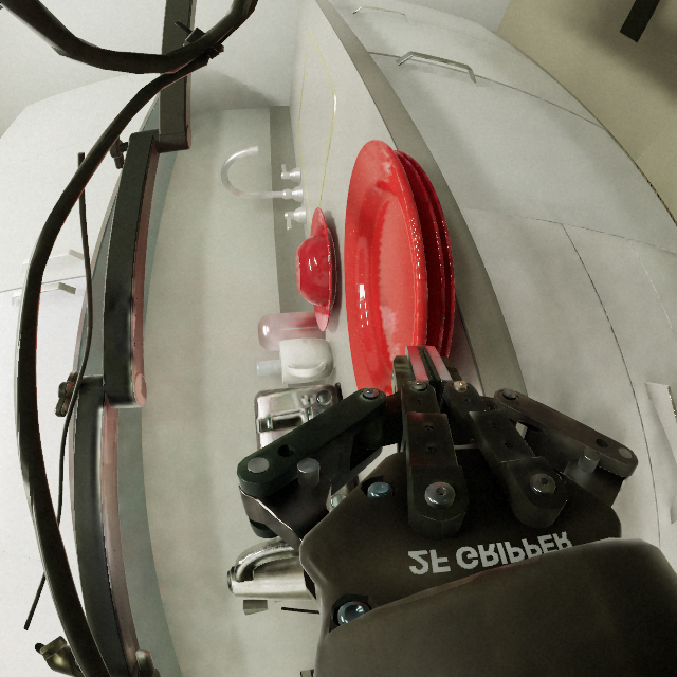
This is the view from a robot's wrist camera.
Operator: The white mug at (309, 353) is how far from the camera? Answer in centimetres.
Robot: I'd say 70 centimetres.
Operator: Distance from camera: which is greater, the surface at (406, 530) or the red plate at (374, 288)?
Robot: I think the red plate at (374, 288).
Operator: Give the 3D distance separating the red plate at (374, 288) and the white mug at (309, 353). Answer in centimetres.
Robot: About 37 centimetres, straight-line.
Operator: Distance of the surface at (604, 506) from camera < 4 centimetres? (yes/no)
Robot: No.
